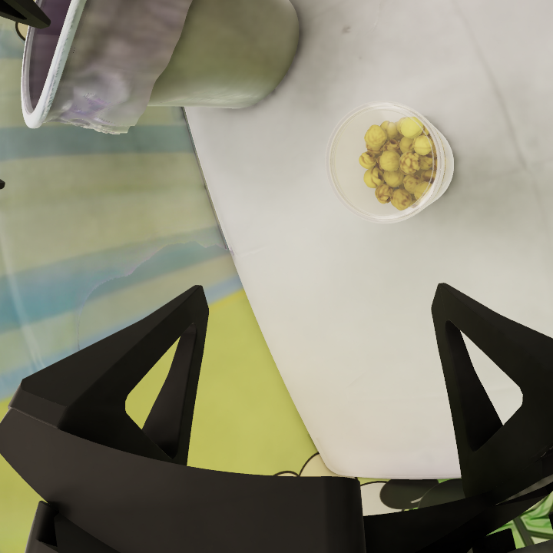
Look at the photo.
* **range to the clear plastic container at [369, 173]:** 23.1 cm
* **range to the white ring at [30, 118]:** 21.6 cm
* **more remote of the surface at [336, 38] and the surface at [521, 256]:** the surface at [336, 38]
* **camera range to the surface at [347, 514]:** 3.5 cm
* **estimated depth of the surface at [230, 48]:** 26.8 cm
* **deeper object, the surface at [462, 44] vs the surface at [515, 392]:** the surface at [515, 392]
